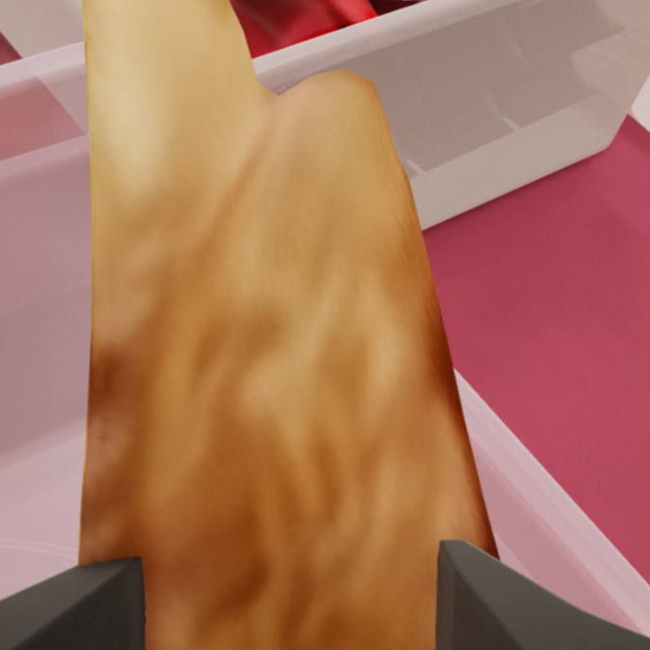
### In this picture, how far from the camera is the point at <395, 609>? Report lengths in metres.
0.128 metres.

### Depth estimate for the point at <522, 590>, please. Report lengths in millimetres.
87 millimetres.

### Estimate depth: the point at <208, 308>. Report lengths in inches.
3.9 inches.

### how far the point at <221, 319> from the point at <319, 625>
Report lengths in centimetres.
4.0 centimetres.

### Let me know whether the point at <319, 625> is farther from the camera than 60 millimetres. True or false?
True.

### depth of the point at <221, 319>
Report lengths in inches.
4.0 inches.

